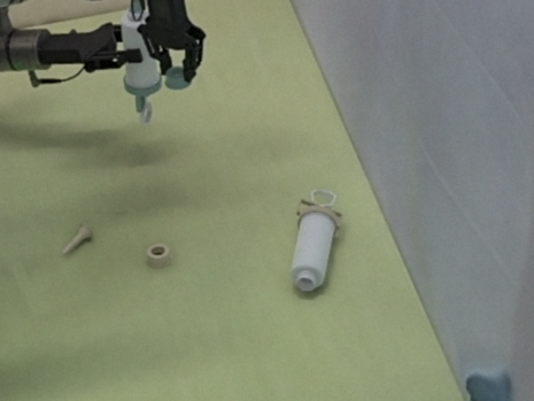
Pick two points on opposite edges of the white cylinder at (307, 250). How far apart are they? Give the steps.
Physical size: about 4.2 cm
Edge pixels: (295, 248), (328, 254)
Size in the image = sqrt((328 - 295)^2 + (254 - 248)^2) = 34 px
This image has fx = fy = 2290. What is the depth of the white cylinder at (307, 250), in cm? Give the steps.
Depth = focal length * physical size / size in the image = 2290 * 4.2 / 34 = 282.9 cm
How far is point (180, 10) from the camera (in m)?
2.869
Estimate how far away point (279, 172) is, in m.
3.063
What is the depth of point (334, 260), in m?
2.904
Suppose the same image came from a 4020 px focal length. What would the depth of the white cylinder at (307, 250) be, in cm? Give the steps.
Depth = focal length * physical size / size in the image = 4020 * 4.2 / 34 = 496.6 cm
